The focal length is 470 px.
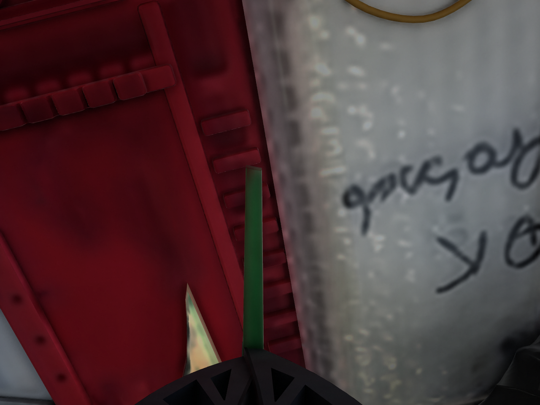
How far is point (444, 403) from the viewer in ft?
0.579

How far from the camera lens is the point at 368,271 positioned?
0.148 m

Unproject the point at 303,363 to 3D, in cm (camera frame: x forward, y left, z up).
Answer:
(17.2, -1.2, -5.9)

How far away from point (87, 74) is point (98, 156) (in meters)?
0.023

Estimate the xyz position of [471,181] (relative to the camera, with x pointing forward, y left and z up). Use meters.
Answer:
(0.141, -0.060, 0.006)

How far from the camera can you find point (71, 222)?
5.60 inches

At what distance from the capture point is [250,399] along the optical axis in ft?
0.304

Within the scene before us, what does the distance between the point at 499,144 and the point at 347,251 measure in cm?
5.4

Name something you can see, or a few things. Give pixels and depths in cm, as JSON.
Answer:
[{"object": "green stick", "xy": [253, 217], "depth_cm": 10.2}, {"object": "yellow rubber bands", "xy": [384, 13], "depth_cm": 11.8}]

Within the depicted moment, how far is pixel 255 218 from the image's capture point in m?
0.102

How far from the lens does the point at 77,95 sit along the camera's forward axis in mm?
123

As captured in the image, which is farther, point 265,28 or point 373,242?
point 373,242

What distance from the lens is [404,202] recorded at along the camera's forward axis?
0.141 m

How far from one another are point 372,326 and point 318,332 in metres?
0.019

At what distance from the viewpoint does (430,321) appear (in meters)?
0.159

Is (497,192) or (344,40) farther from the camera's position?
(497,192)
